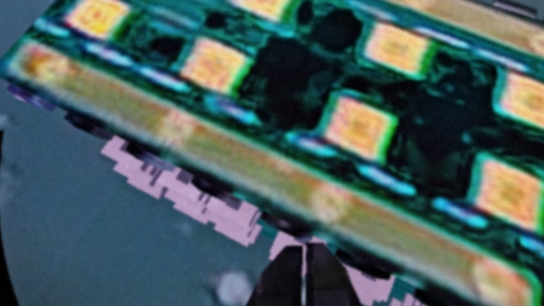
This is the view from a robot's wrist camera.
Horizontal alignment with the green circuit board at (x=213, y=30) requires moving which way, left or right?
Left.
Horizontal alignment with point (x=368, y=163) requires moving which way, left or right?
Right.
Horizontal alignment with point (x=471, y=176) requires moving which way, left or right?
Right.
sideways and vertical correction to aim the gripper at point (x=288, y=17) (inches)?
Left: 0 in / up: 2 in.
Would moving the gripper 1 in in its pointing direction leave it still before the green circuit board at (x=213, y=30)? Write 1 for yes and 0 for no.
1
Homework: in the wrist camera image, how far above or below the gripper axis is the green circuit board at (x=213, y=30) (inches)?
Up: 2 in.
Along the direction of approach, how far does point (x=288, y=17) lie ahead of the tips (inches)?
2 in.
